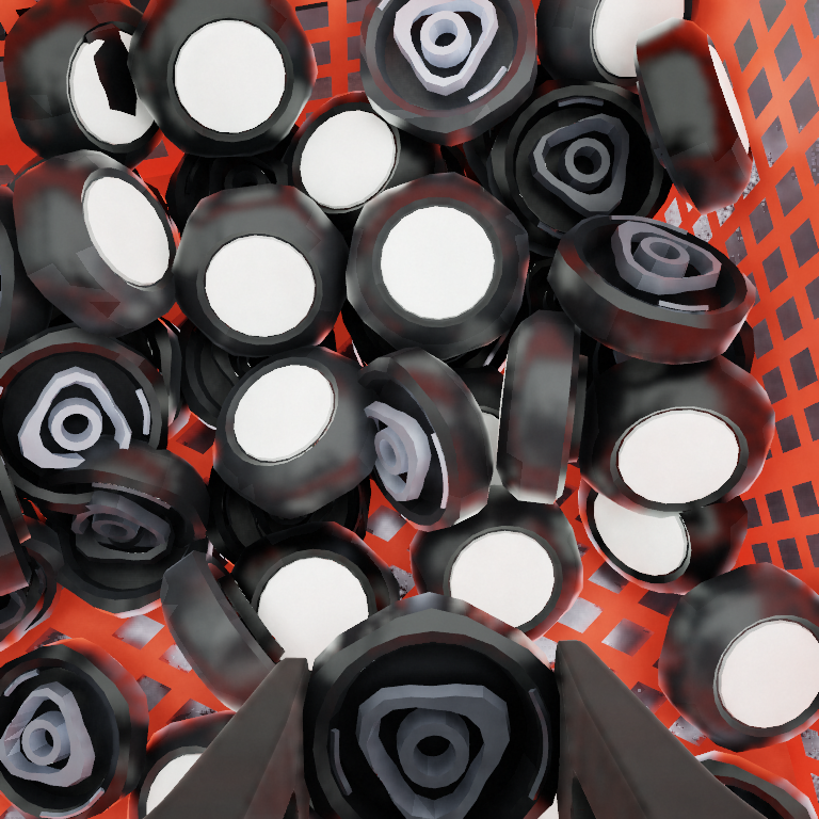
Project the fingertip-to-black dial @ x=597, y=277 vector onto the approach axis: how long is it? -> Approximately 4.3cm
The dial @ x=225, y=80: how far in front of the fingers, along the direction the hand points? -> Approximately 7.6cm
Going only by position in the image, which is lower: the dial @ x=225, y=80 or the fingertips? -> The fingertips
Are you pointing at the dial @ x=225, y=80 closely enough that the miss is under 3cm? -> Nope
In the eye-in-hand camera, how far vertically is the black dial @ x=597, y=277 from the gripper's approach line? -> 3.7cm up
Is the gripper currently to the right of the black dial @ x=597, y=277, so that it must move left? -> Nope
